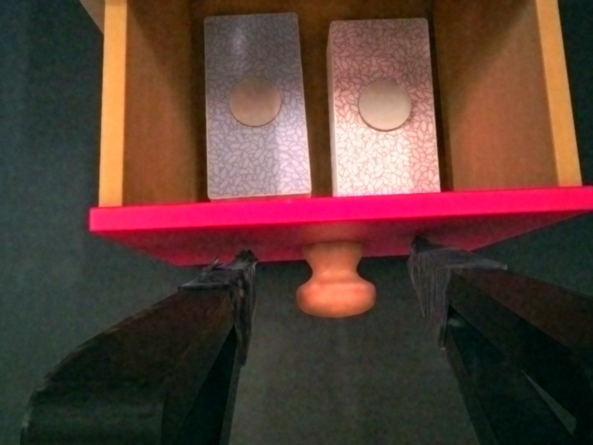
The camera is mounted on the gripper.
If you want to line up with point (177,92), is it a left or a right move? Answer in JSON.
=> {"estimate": "left"}
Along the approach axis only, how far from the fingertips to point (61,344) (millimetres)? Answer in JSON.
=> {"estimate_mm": 31}
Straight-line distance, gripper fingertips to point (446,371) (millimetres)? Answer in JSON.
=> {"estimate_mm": 91}
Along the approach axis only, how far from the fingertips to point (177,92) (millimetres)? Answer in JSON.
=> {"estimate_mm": 60}
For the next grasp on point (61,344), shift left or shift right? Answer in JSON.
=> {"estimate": "left"}
